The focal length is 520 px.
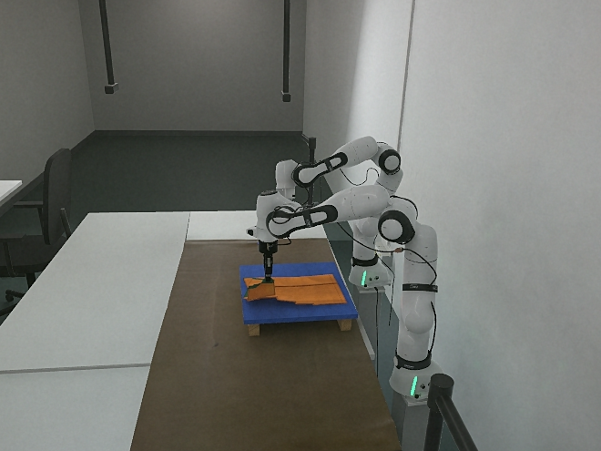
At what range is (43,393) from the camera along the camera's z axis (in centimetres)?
170.7

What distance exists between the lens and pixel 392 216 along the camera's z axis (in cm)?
164.7

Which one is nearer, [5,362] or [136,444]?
[136,444]

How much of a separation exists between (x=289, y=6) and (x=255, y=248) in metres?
1.349

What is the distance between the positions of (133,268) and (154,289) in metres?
0.260

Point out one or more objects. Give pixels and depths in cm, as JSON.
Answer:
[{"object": "board", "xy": [251, 318], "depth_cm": 200.0}, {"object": "shirt", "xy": [326, 288], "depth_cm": 223.0}]

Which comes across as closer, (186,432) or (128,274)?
(186,432)

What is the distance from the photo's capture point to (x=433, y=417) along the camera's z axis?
3.579ft

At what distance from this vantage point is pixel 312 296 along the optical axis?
215.9cm

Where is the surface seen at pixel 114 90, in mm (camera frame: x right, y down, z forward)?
(-655, -473, 1859)

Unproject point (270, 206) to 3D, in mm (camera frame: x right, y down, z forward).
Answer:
(-106, -68, 1876)

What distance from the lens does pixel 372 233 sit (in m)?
2.483

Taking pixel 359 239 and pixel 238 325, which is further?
pixel 359 239

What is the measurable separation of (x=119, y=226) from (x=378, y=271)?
1526 millimetres

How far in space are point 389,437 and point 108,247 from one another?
1.851 metres

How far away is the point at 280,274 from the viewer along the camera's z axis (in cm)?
234.9

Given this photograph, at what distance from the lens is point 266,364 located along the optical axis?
187.3 centimetres

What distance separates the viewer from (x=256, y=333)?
6.691ft
